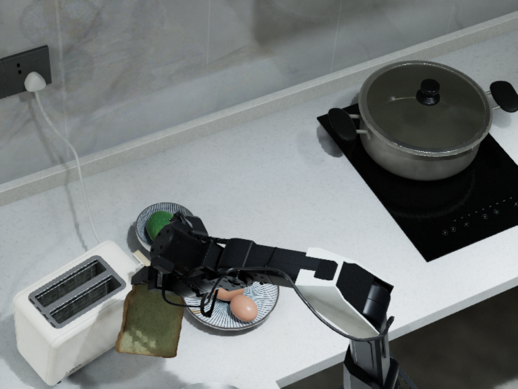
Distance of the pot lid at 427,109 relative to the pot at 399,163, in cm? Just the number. 12
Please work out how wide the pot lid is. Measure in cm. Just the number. 26
